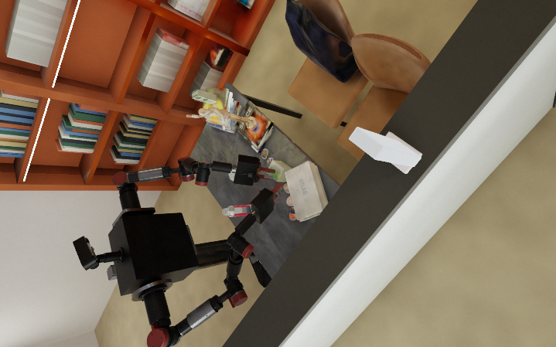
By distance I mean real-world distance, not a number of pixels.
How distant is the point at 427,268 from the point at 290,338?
1087mm

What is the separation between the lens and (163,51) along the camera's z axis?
246.4 cm

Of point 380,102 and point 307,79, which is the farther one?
point 307,79

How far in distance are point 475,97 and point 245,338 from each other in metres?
0.988

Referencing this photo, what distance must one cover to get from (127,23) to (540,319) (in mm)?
3135

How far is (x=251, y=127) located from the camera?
63.51 inches

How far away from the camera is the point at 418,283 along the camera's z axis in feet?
5.987

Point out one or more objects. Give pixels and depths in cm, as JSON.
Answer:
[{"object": "wooden figure mannequin", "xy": [253, 122], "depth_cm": 160.6}, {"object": "dark blue backpack", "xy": [315, 38], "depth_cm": 133.7}]

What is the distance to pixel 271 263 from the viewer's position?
1579mm

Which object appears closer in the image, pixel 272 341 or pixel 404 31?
pixel 272 341

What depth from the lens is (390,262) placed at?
1391mm

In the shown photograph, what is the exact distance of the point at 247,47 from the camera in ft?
9.212

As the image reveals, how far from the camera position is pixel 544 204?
1460 mm

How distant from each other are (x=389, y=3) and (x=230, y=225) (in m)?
2.199

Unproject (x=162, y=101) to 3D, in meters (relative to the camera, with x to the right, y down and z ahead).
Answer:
(-1.045, -0.660, 2.793)

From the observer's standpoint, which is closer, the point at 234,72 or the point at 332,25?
the point at 332,25

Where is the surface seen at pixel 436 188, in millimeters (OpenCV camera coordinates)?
(504, 44, 973)

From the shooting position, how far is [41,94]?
82.59 inches
